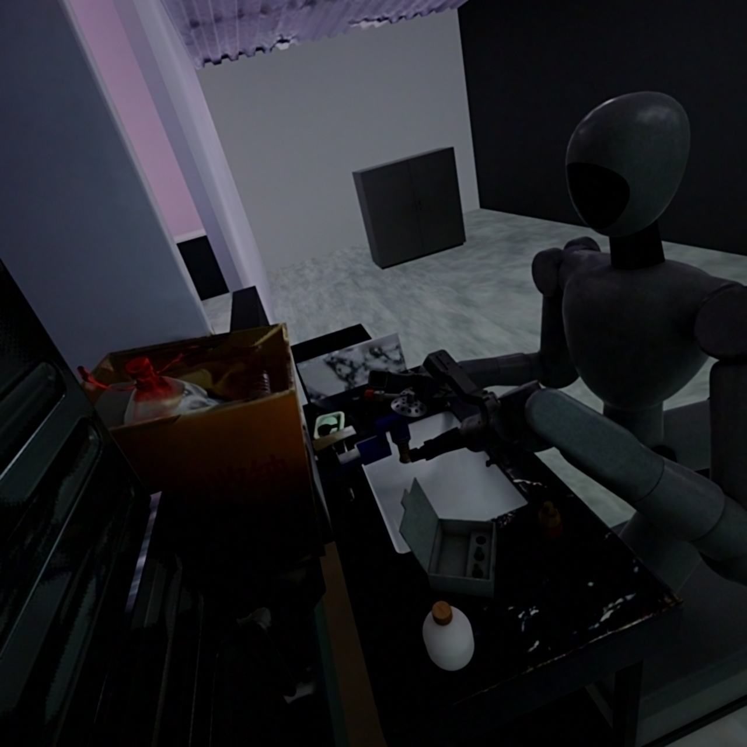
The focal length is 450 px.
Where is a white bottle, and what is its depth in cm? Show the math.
Position in the image: (453, 641)
Edges: (425, 644), (472, 633)
Apparent size = sqrt((472 - 425)**2 + (644 - 633)**2) = 48 px
Actual size ~ 7.3 cm
Depth = focal length * actual size / apparent size = 450 * 7.3 / 48 = 68.4 cm
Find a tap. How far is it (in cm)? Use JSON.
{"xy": [330, 463], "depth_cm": 99.2}
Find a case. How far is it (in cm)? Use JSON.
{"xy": [443, 556], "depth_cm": 85.9}
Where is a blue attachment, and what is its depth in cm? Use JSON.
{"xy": [369, 455], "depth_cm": 102.3}
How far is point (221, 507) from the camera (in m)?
1.065
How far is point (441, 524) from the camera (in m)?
0.891
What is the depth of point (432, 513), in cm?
86.6
